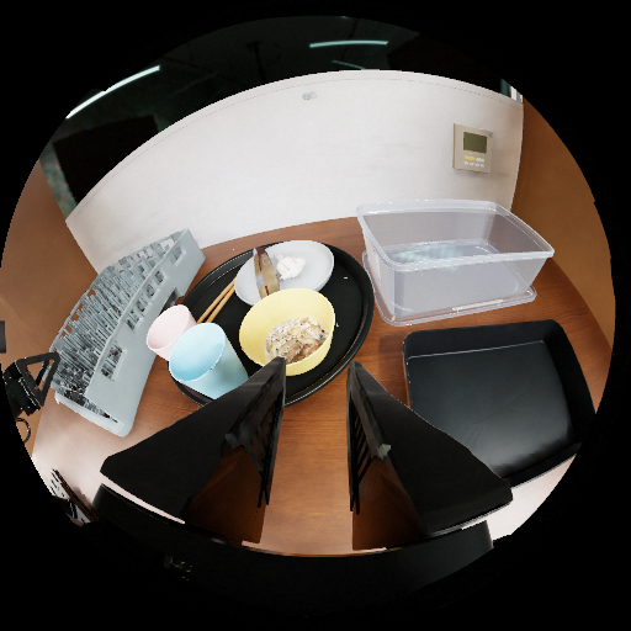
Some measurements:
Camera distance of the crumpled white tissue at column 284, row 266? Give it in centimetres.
37.8
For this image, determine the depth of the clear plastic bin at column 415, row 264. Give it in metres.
0.206
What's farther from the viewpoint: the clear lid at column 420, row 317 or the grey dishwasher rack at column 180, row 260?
grey dishwasher rack
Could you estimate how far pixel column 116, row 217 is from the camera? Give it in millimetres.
468
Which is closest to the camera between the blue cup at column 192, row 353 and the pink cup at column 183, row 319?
blue cup
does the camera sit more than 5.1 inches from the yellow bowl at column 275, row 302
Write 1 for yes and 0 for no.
1
